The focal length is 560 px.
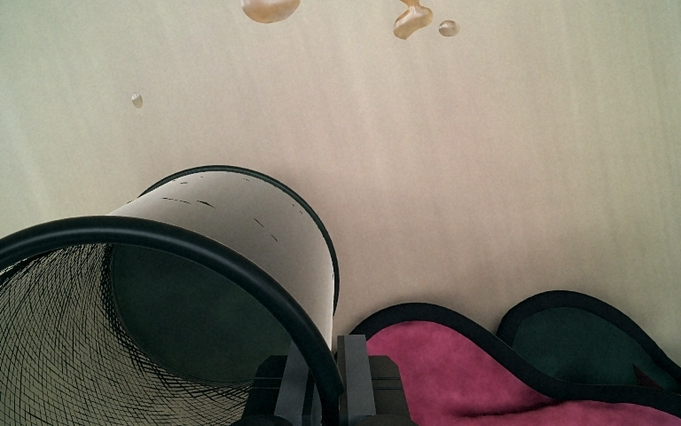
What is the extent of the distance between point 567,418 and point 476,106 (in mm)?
132

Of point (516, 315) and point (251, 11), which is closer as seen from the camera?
point (251, 11)

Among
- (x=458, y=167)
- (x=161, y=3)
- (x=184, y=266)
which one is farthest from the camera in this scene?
(x=458, y=167)

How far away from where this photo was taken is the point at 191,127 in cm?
23.7

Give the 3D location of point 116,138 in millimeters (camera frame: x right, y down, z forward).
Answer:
(-95, -31, 236)

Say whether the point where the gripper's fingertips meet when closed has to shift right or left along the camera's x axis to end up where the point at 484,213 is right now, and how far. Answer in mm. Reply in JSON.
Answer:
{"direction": "right", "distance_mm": 68}

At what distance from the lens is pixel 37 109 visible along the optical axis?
23.2 cm

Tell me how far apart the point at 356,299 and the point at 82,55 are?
0.156 m

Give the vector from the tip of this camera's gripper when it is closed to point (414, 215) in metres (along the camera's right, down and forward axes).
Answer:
(0.036, -0.039, 0.119)

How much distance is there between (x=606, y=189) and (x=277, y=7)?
6.50 inches

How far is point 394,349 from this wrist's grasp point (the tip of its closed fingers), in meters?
0.126

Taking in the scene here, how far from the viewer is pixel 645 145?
249mm

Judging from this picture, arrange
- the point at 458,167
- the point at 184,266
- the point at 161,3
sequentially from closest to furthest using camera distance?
1. the point at 184,266
2. the point at 161,3
3. the point at 458,167

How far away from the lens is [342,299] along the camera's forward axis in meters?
0.256

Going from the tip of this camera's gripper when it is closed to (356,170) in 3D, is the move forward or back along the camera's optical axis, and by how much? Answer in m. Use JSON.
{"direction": "forward", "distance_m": 0.114}

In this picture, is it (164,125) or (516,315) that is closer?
(164,125)

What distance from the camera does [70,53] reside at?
22.9cm

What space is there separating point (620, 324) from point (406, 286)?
0.321ft

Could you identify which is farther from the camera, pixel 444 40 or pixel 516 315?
pixel 516 315

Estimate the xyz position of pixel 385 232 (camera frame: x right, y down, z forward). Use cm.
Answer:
(2.0, 0.9, 25.1)

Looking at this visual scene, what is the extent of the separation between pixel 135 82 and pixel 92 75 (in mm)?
17

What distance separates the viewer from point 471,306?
260 mm

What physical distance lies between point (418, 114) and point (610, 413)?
0.466 ft

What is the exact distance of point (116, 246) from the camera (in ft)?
0.651

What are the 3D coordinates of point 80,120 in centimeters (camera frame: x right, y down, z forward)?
(-10.9, -3.9, 23.4)

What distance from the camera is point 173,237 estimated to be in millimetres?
100

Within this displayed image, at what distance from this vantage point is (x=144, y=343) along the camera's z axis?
20.7 centimetres
